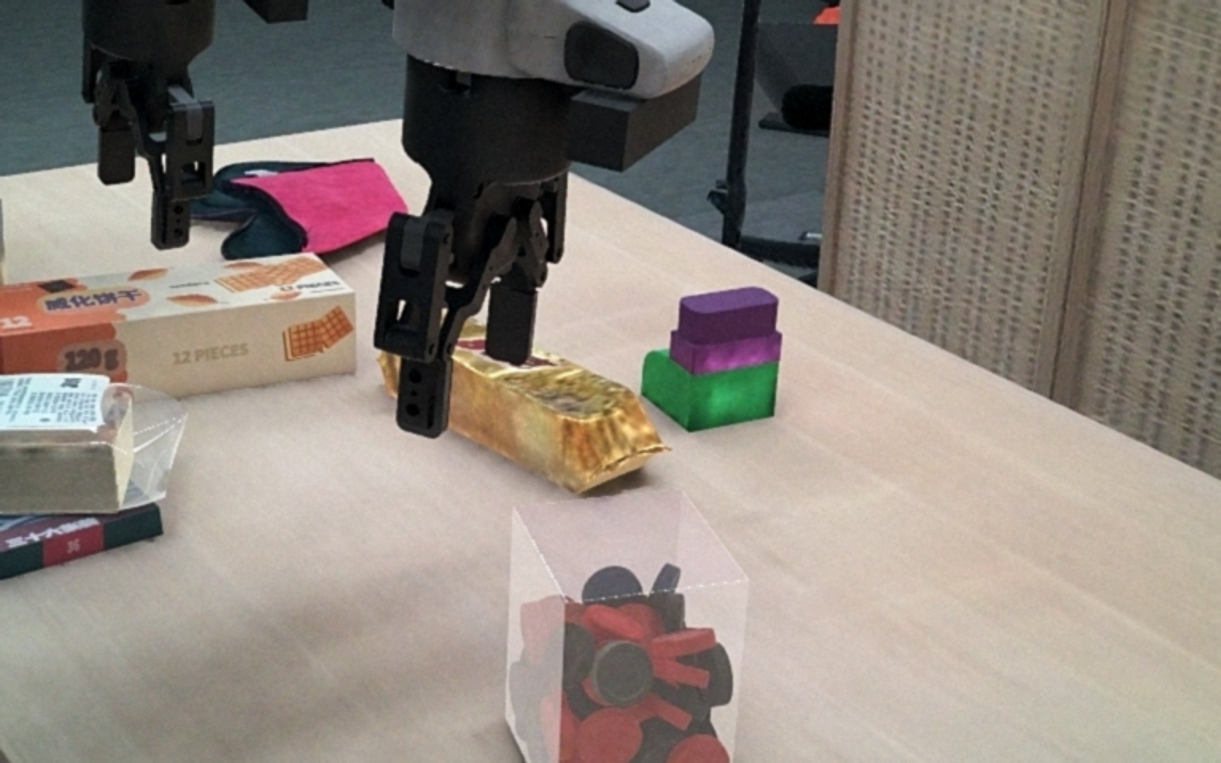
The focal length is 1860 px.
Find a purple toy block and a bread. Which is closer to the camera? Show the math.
Purple toy block: at (695, 345), depth ≈ 111.4 cm
Bread: at (54, 426), depth ≈ 95.5 cm
Depths: 95.5 < 111.4
Closer to the camera: bread
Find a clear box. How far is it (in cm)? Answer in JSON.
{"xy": [612, 590], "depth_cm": 74.6}
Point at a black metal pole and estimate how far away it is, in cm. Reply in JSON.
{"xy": [736, 209], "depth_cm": 222.1}
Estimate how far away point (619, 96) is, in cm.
74.3
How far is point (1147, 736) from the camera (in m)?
0.859
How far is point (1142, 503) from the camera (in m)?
1.077
